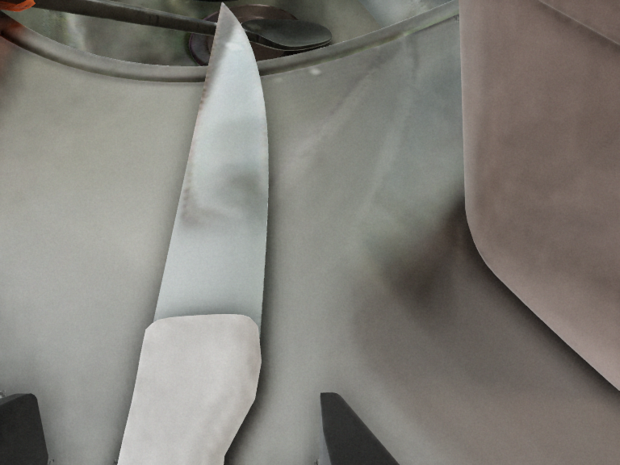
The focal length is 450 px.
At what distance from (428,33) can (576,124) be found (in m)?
0.121

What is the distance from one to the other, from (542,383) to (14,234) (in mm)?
133

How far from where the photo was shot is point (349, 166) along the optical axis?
0.129 m

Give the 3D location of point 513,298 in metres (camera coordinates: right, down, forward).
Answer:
(0.048, 0.016, 0.107)

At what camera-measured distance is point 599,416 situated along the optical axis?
93mm

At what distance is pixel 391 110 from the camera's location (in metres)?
0.140

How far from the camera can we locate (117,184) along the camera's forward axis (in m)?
0.126

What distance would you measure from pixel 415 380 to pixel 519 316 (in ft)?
0.098

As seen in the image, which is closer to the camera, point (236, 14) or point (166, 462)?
point (166, 462)

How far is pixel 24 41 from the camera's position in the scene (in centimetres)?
16.0

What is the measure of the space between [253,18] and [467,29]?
373 millimetres

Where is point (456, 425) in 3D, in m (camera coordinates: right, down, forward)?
(0.030, 0.040, 0.093)

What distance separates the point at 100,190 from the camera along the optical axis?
125 millimetres

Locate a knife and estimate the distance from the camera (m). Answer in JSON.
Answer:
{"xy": [180, 412], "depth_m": 0.080}

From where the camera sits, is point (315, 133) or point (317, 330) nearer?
point (317, 330)

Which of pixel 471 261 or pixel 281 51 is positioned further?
pixel 281 51

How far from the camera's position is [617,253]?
0.064 metres

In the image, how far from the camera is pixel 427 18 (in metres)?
0.165
